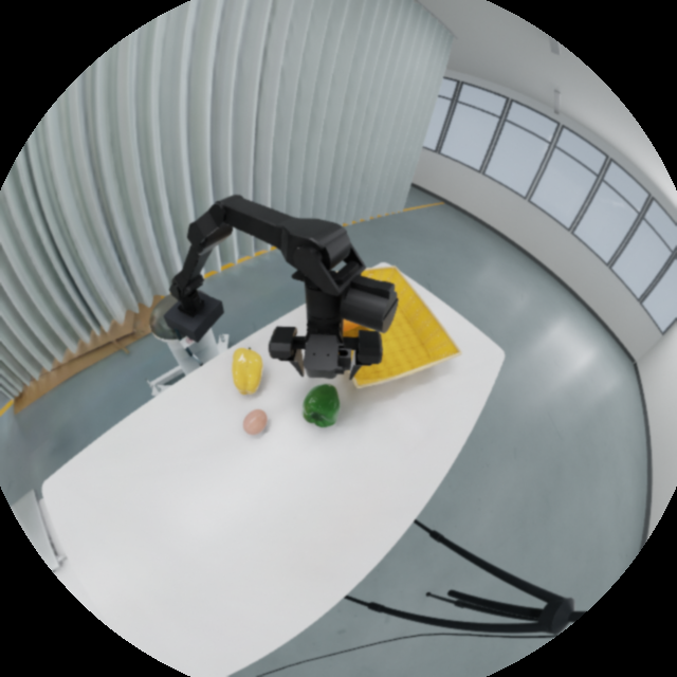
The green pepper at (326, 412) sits 19.0 inches from the camera.
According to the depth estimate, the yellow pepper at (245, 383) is 20.3 inches from the camera.
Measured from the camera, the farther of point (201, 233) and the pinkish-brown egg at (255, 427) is the pinkish-brown egg at (255, 427).
